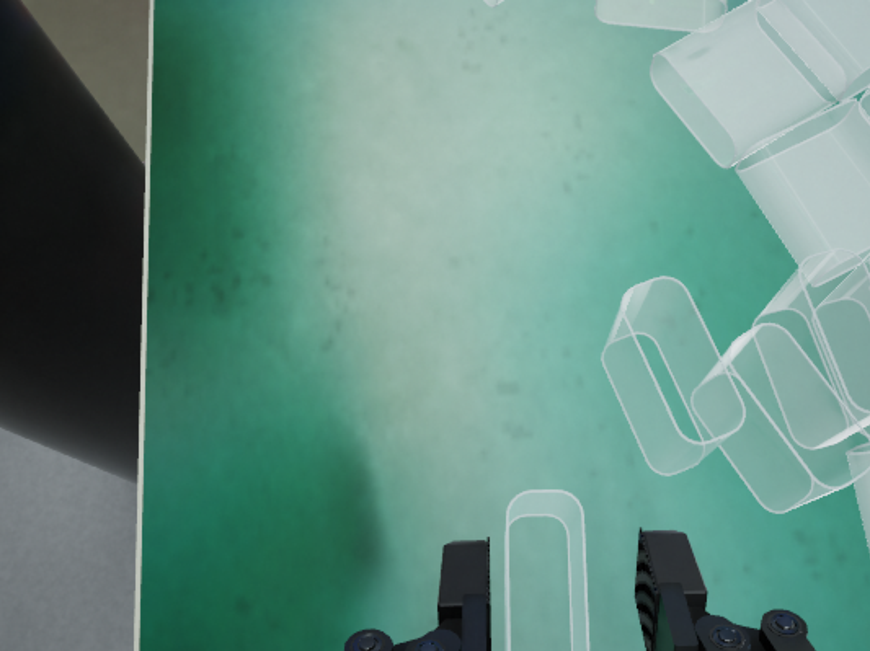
### Using the camera on my hand, how far up or down is point (10, 217) from where I point? Give it in mm.
29 up

### Which is the closer one to the gripper tips, the loose clear case at (776, 446) or point (129, 266)?
loose clear case at (776, 446)

### Estimate depth: point (36, 193). Give it in mm.
272

### How far forward along the tool axis does point (10, 217) sit relative to the gripper's fingertips? Give it in mm.
125

### lateral delta fingertips to point (36, 193)
Give it in mm.
151 to the left

### How far must the arm move sideways so the gripper is aligned with point (10, 217)? Give it in mm.
156 to the left

